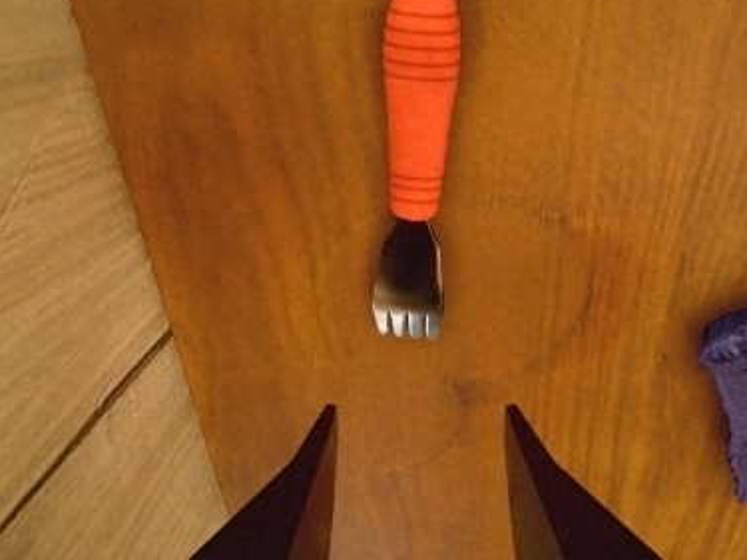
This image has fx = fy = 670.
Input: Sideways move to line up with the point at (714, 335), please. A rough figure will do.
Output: 11cm right.
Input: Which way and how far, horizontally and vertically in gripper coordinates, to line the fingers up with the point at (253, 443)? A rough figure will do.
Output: 8cm left, 8cm down.
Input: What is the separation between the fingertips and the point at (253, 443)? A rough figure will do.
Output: 16cm.
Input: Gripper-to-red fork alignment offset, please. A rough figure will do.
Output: 0cm right, 8cm up.
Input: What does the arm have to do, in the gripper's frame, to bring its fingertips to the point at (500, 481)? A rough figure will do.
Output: 4cm right, 10cm down, 12cm forward.
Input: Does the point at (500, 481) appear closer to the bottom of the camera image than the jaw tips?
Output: Yes.
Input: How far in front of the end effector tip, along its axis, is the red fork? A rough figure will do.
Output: 5cm.
